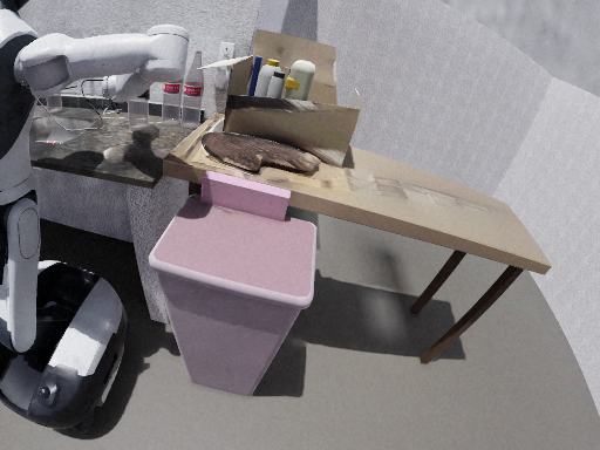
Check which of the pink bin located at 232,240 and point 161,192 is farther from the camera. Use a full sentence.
As for the pink bin located at 232,240 and point 161,192, the farther away is point 161,192.
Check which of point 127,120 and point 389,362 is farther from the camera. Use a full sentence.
As for point 127,120 and point 389,362, the farther away is point 389,362.
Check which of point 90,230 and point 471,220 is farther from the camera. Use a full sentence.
As for point 90,230 and point 471,220, the farther away is point 90,230.
